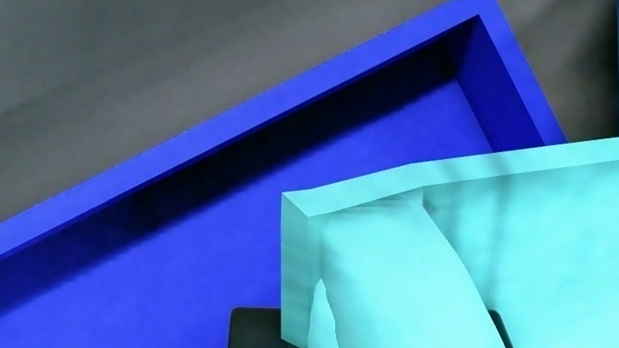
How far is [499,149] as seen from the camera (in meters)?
0.293

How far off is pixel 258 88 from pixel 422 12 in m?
0.069

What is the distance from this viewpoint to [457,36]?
28.2 cm

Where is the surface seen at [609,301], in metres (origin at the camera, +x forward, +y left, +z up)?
(0.078, -0.029, -0.012)

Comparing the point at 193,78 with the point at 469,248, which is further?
the point at 193,78

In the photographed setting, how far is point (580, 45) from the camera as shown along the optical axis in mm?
316

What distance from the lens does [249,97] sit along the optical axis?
0.930 ft

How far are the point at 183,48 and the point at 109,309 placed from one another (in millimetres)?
93

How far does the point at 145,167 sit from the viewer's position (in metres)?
0.234

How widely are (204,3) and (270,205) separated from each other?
0.075 meters

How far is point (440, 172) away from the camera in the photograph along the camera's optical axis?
0.223 ft

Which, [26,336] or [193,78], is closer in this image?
[26,336]

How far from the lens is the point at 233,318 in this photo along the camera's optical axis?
0.071 metres

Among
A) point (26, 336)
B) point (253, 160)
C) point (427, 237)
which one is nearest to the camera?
point (427, 237)

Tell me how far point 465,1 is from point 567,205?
0.659 ft

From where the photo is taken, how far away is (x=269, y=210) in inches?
10.90

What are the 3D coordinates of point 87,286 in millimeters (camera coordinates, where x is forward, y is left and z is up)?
(261, 73, -37)

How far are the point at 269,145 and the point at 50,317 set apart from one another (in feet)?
0.304

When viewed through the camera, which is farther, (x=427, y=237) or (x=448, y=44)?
(x=448, y=44)

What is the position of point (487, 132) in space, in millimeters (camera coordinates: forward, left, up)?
(295, -65, 15)

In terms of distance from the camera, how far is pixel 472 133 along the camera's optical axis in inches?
11.69

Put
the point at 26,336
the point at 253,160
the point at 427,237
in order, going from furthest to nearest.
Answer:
the point at 253,160
the point at 26,336
the point at 427,237
